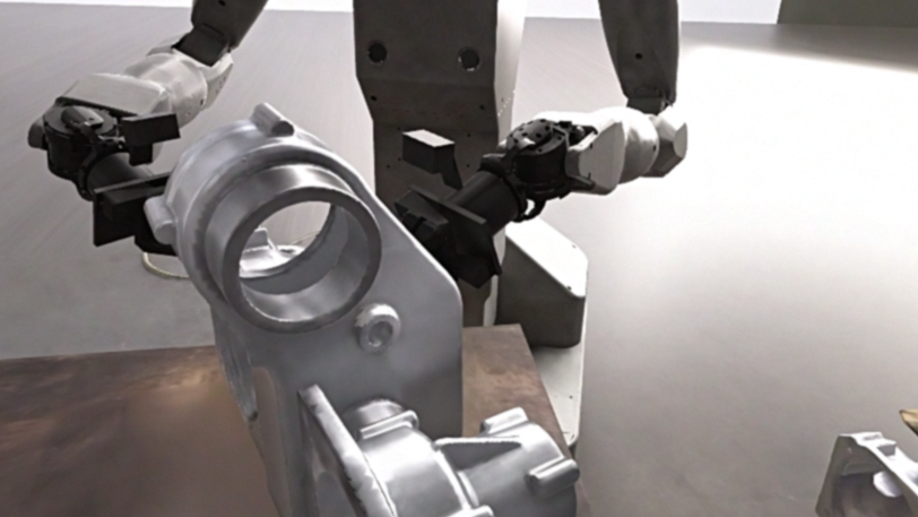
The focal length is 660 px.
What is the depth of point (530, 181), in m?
0.654
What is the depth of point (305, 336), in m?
0.444
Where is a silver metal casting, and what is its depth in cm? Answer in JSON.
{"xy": [374, 313], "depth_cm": 46.1}
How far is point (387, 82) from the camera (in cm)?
85.4
